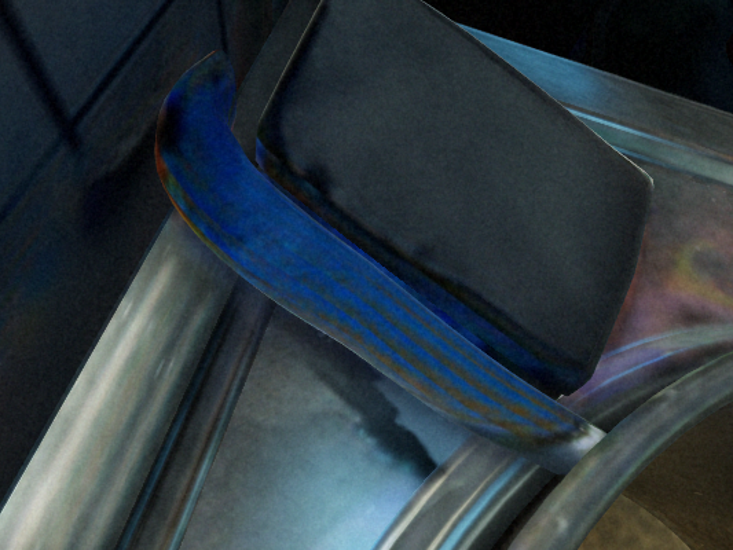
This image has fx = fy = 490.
Of the two, pixel x=539, y=215 and pixel x=590, y=527, which is closest to the camera?
Answer:
Pixel x=590, y=527.
Report the depth value at pixel x=484, y=182.
Answer:
About 16.8 cm.
Work out how far pixel x=590, y=527 is from the blue curved strip seen at x=369, y=310.
Answer:
About 7.1 cm.
How far away from the viewer does the blue curved strip seen at x=369, y=310 sit?
Answer:
About 13.0 cm.
Find the depth of pixel x=662, y=418.
Answer:
About 12.0 cm.
distance from camera to pixel x=394, y=113?
Answer:
About 17.1 cm.
